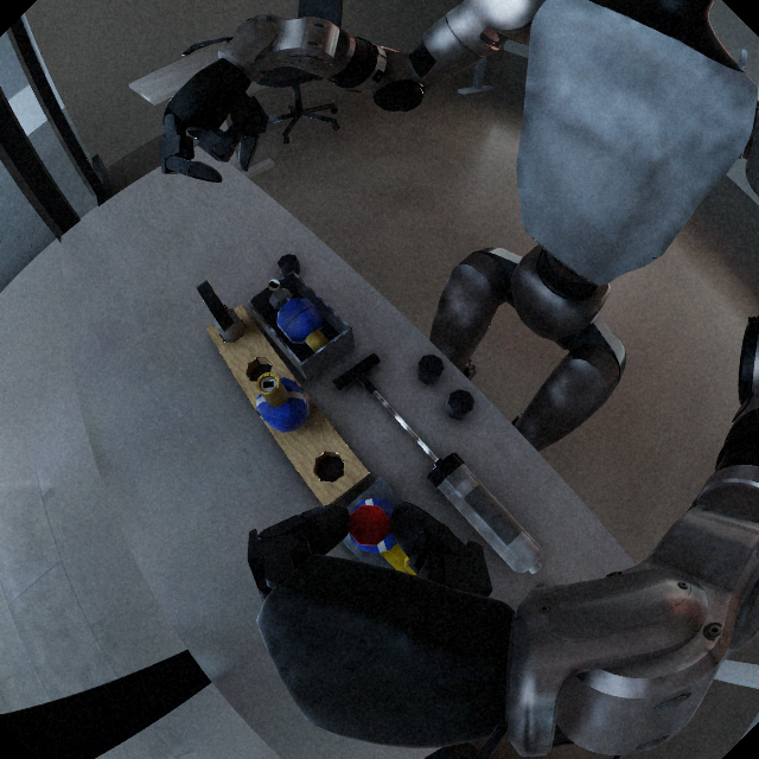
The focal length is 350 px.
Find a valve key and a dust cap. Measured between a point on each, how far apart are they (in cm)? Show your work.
Valve key: at (372, 527), depth: about 17.4 cm
Dust cap: at (433, 363), depth: about 38.4 cm
Difference in the image plane: about 11.4 cm
Depth difference = 38.4 - 17.4 = 21.0 cm
Total distance = sqrt(difference in the image plane^2 + depth difference^2) = sqrt(11.4^2 + 21.0^2) = 23.9 cm
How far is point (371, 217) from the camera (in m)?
1.587
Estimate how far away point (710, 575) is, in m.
0.061
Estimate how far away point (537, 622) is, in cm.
7.2
